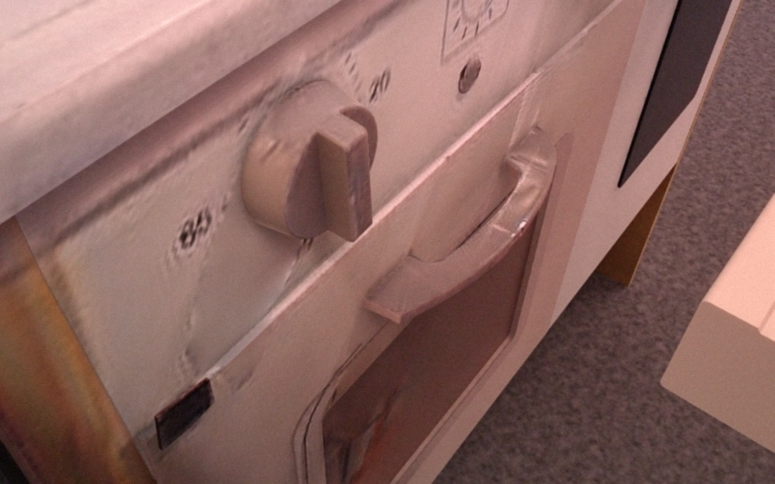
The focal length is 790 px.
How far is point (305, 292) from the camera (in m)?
0.25
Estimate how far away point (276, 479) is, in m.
0.30
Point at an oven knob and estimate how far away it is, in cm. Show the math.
Location: (289, 193)
Edge pixels: (304, 238), (314, 79)
Size in the image = sqrt((314 - 304)^2 + (238 - 79)^2) = 159 px
Physical size: about 4.2 cm
Depth = focal length * physical size / size in the image = 790 * 4.2 / 159 = 20.9 cm
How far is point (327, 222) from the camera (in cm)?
21.8
